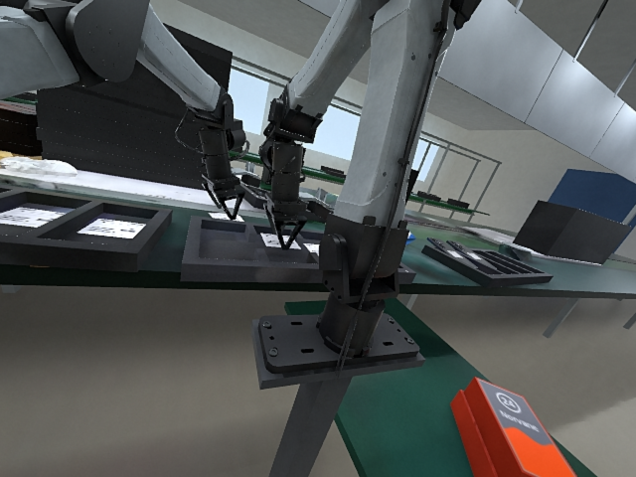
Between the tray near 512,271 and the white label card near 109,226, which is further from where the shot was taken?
the tray

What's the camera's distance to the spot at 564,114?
about 1085 mm

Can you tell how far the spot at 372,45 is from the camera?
about 226 mm

